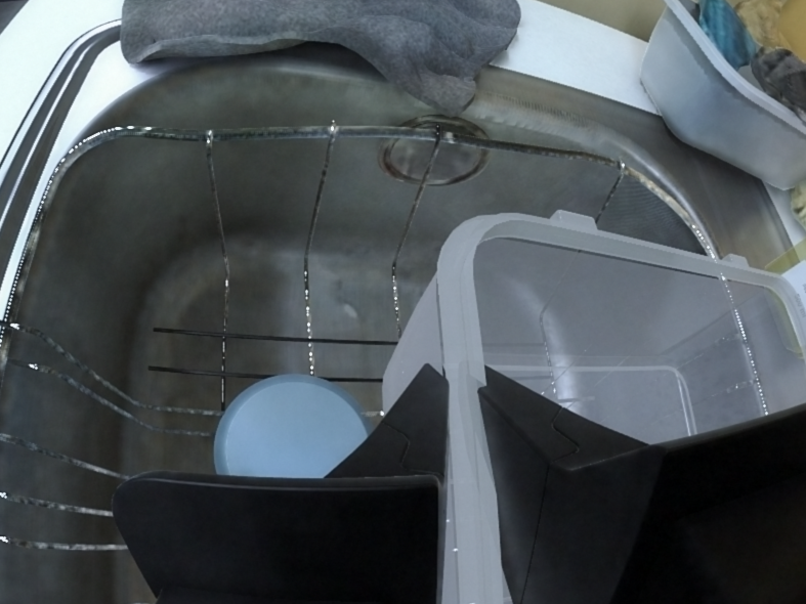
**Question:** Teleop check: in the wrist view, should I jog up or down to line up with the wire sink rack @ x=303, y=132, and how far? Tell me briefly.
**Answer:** Should be 58mm up.

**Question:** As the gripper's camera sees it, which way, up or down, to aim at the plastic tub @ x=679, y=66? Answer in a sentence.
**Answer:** Head up to aim at the plastic tub @ x=679, y=66.

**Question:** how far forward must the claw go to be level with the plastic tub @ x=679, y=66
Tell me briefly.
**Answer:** 184mm forward.

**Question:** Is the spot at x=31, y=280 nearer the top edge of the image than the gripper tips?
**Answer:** Yes.

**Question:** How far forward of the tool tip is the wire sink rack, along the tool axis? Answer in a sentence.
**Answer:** It's 109mm.

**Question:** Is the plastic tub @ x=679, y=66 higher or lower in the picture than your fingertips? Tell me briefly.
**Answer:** The plastic tub @ x=679, y=66 is higher in the picture.

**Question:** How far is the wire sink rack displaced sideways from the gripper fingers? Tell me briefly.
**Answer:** Just about 50mm to the left.

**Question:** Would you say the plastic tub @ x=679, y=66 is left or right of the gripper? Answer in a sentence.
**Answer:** I'd say right.

